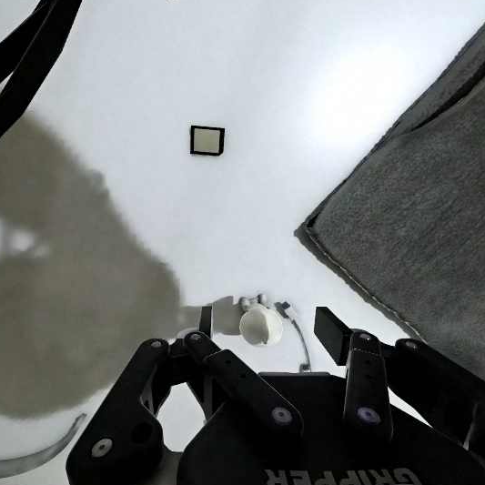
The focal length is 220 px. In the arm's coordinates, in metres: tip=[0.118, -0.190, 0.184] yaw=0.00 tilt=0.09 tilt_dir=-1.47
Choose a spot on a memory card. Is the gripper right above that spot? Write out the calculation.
Memory card: at (198, 146)
Going straight down, the gripper lands at: (247, 269)
Gap right in the picture ≈ -0.052 m
Gap up in the picture ≈ 0.127 m
Picture right, in the arm's axes = (cos(yaw), sin(yaw)) = (cos(0.00), sin(0.00)) = (1.000, 0.000)
Picture up, in the arm's axes = (-sin(yaw), cos(yaw)) = (0.000, 1.000)
Move = gap right × picture right + gap up × picture up = -0.052 × (1.000, 0.000) + 0.127 × (0.000, 1.000) = (-0.052, 0.127) m
New position = tip + move = (0.118, -0.190) + (-0.052, 0.127) = (0.066, -0.063) m
Distance to move = √((-0.052)² + 0.127²) = 0.137 m
Lined up (within 0.02 m)? 0.137 ≥ 0.02, so no
